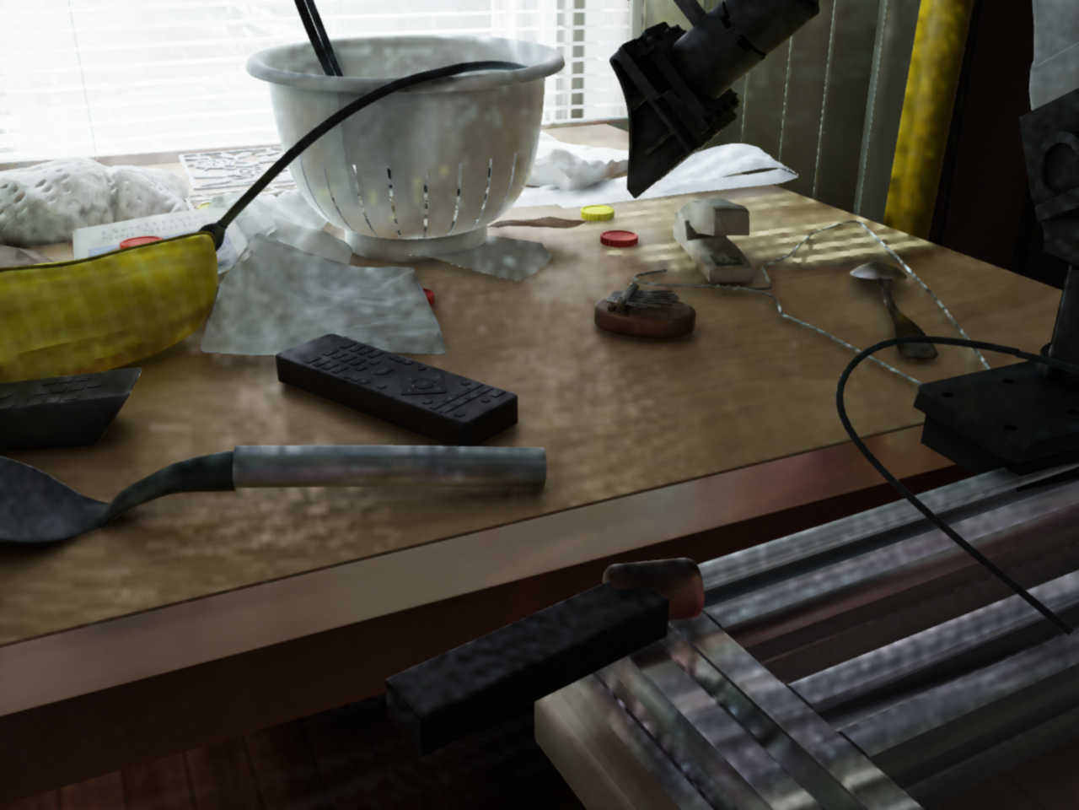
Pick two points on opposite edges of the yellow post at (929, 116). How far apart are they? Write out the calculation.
Actual size ≈ 6.3 cm
Edges: (902, 111), (950, 120)
Apparent size = √((950 - 902)² + (120 - 111)²) = 49 px
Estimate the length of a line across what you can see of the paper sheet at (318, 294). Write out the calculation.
Actual size ≈ 15.1 cm
Edges: (217, 294), (424, 294)
Apparent size = 424 - 217 = 207 px
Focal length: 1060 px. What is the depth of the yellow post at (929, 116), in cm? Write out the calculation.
Depth = focal length · actual size / apparent size = 1060 · 6.3 / 49 = 136.3 cm
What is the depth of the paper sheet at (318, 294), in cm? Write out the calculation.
Depth = focal length · actual size / apparent size = 1060 · 15.1 / 207 = 77.3 cm
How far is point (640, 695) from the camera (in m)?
0.37
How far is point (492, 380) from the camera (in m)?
0.68
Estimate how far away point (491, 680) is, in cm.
32.8
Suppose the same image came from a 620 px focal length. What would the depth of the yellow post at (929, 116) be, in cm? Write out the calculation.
Depth = focal length · actual size / apparent size = 620 · 6.3 / 49 = 79.7 cm
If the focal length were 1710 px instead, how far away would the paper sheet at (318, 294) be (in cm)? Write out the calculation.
Depth = focal length · actual size / apparent size = 1710 · 15.1 / 207 = 124.7 cm
